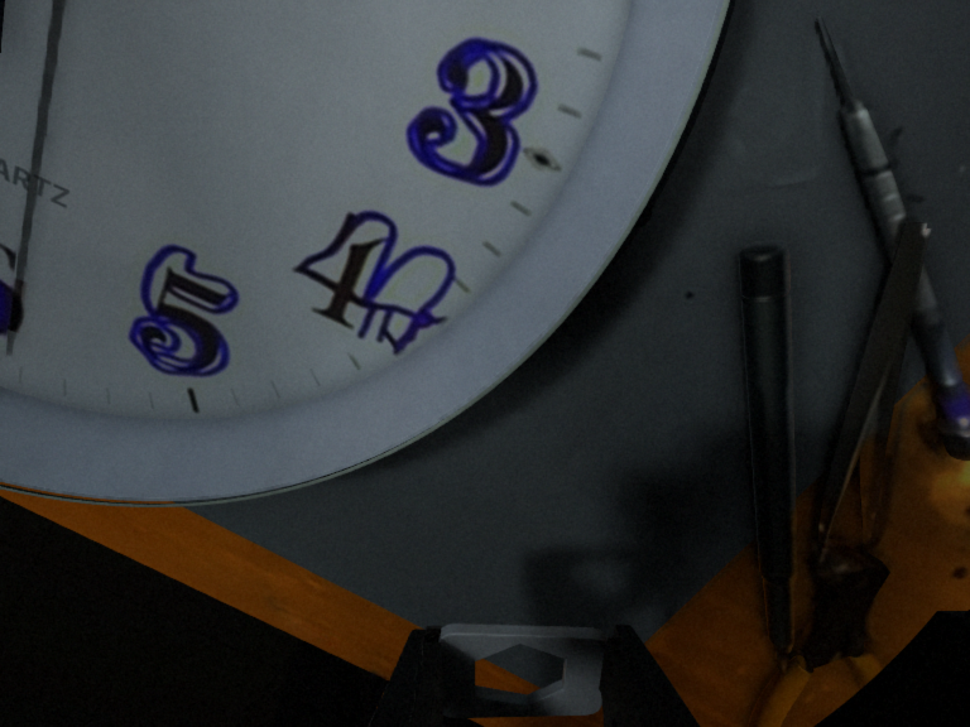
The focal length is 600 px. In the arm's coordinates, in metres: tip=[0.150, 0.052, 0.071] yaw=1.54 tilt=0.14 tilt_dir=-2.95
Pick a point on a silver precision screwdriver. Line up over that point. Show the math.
Silver precision screwdriver: pixel (886, 186)
Spot straight below the gripper: (515, 450)
Offset right in the picture ≈ 0.082 m
Offset up in the picture ≈ 0.074 m
Picture right, in the arm's axes = (cos(yaw), sin(yaw)) = (cos(1.54), sin(1.54)) = (0.031, 1.000)
Picture up, in the arm's axes = (-sin(yaw), cos(yaw)) = (-1.000, 0.031)
Move = offset right × picture right + offset up × picture up = 0.082 × (0.031, 1.000) + 0.074 × (-1.000, 0.031) = (-0.071, 0.084) m
Goal = tip + move = (0.150, 0.052) + (-0.071, 0.084) = (0.079, 0.136) m
Distance to move = √((-0.071)² + 0.084²) = 0.110 m
Lined up already (within 0.02 m)? 0.110 ≥ 0.02, so no
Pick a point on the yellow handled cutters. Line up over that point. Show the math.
Yellow handled cutters: pixel (854, 592)
Spot straight below the gripper: (515, 450)
Offset right in the picture ≈ 0.102 m
Offset up in the picture ≈ -0.044 m
Picture right, in the arm's axes = (cos(yaw), sin(yaw)) = (cos(1.54), sin(1.54)) = (0.031, 1.000)
Picture up, in the arm's axes = (-sin(yaw), cos(yaw)) = (-1.000, 0.031)
Move = offset right × picture right + offset up × picture up = 0.102 × (0.031, 1.000) + (-0.044) × (-1.000, 0.031) = (0.047, 0.101) m
Goal = tip + move = (0.150, 0.052) + (0.047, 0.101) = (0.197, 0.153) m
Distance to move = √(0.047² + 0.101²) = 0.111 m
Lined up already (within 0.02 m)? 0.111 ≥ 0.02, so no
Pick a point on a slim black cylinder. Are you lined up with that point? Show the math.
Slim black cylinder: pixel (772, 331)
Spot straight below the gripper: (515, 450)
Offset right in the picture ≈ 0.060 m
Offset up in the picture ≈ 0.041 m
Picture right, in the arm's axes = (cos(yaw), sin(yaw)) = (cos(1.54), sin(1.54)) = (0.031, 1.000)
Picture up, in the arm's axes = (-sin(yaw), cos(yaw)) = (-1.000, 0.031)
Move = offset right × picture right + offset up × picture up = 0.060 × (0.031, 1.000) + 0.041 × (-1.000, 0.031) = (-0.039, 0.061) m
Goal = tip + move = (0.150, 0.052) + (-0.039, 0.061) = (0.111, 0.113) m
Distance to move = √((-0.039)² + 0.061²) = 0.072 m
Lined up (within 0.02 m)? 0.072 ≥ 0.02, so no
